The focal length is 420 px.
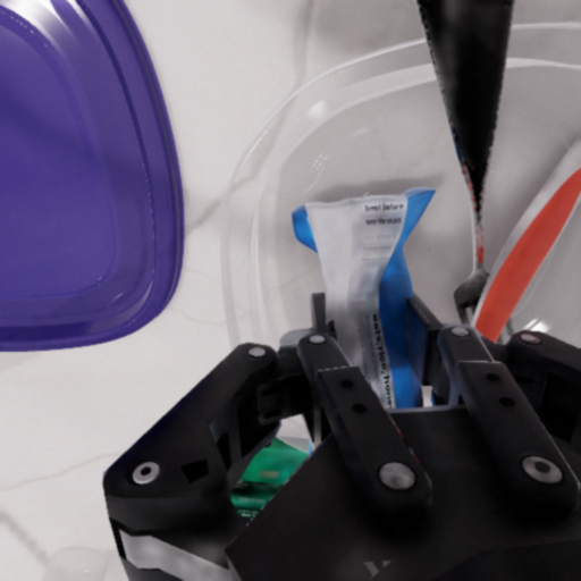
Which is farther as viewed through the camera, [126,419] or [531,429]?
[126,419]

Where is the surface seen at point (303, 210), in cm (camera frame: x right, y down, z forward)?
(0.5, -2.8, 14.7)

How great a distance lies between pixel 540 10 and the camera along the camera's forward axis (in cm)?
13.8

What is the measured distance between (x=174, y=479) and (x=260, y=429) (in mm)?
47

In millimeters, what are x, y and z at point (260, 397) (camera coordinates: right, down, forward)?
(-9, 30, 117)

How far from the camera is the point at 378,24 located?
0.138m

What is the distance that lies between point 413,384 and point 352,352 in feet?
0.124

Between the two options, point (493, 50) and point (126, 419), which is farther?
point (126, 419)

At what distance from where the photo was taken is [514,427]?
8.2 cm

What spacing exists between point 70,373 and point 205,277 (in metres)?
0.099

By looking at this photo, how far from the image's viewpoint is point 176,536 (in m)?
0.077

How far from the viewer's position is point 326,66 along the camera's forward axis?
145 millimetres

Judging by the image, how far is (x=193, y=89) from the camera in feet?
0.484

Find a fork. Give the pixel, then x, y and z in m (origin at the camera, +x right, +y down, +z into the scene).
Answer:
(483, 32), at (0.042, -0.056, 0.090)

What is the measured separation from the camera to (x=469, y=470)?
0.080 metres

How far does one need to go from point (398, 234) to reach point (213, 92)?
0.272ft

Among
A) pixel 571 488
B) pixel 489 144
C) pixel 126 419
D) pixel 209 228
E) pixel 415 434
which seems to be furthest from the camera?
pixel 126 419

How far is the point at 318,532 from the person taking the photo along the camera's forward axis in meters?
0.070
